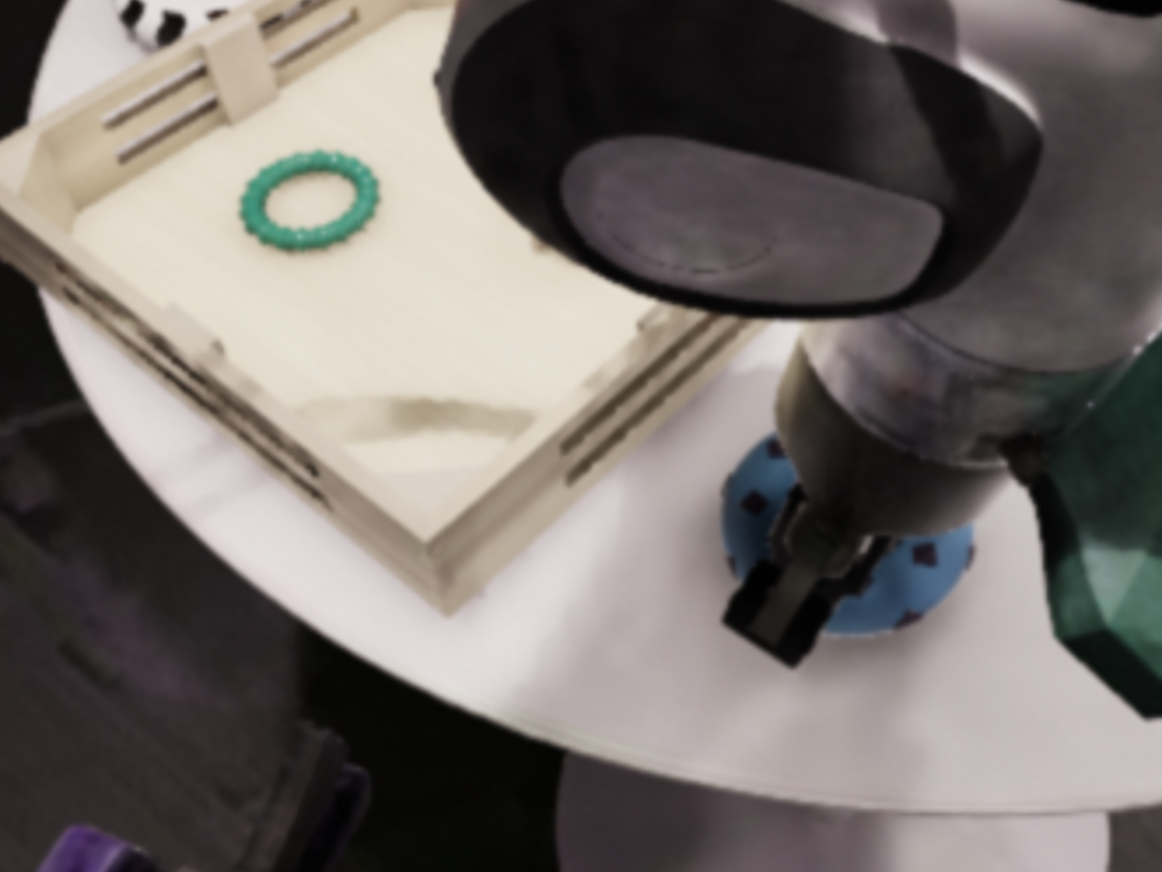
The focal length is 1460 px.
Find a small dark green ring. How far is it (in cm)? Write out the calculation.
Position in the image: (365, 180)
Edge pixels: (238, 201), (381, 201)
Span in the image = 381 - 238 = 143 px
Actual span ~ 6.5 cm
Distance = focal length * actual span / span in the image = 1460 * 6.5 / 143 = 66.4 cm
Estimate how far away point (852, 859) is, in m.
1.553
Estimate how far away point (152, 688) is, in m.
1.695
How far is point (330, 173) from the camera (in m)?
0.697
